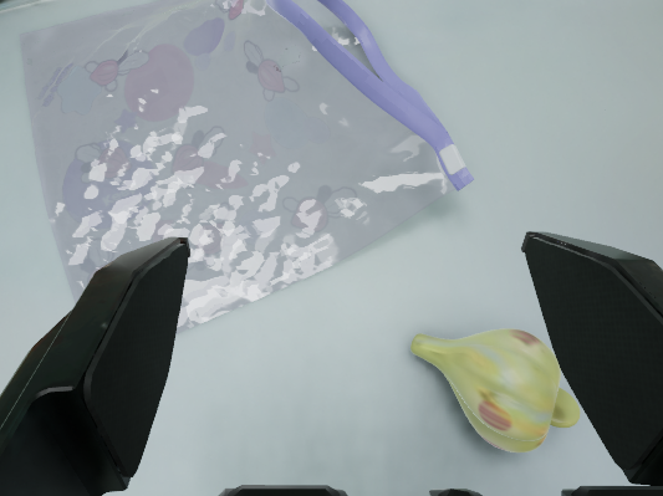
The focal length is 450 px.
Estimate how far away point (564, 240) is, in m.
0.097
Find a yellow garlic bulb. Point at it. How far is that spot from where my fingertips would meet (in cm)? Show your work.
Where the fingertips would meet: pixel (360, 241), depth ≈ 11.1 cm
Yellow garlic bulb: pixel (486, 378), depth ≈ 21.6 cm
Ahead = object depth - fingertip depth = 21.6 - 11.1 = 10.5 cm
Right of the fingertips ≈ 7.3 cm
Down from the fingertips ≈ 6.5 cm
Straight-line distance = sqrt(ahead^2 + right^2 + down^2) = sqrt(10.5^2 + 7.3^2 + 6.5^2) = 14.3 cm
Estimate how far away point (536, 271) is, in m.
0.104
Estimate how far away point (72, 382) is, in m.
0.061
